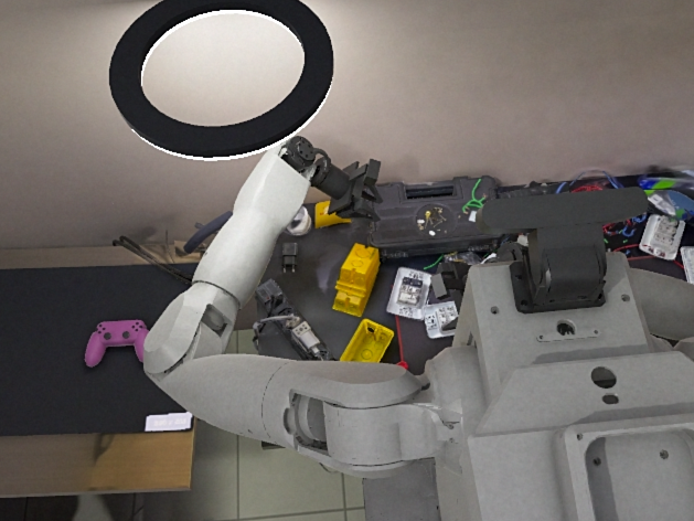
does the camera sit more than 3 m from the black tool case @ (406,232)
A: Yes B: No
B
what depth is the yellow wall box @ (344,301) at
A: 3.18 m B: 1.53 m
B
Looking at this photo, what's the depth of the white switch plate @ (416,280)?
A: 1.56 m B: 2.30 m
A
